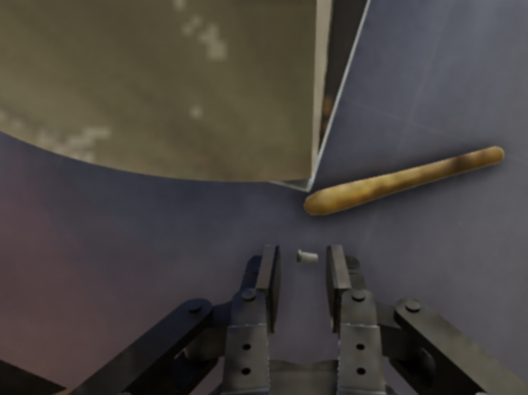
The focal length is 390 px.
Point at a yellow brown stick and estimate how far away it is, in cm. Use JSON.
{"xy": [403, 179], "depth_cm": 20.3}
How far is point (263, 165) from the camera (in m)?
0.13
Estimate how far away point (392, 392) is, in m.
0.10
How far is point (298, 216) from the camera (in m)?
0.21
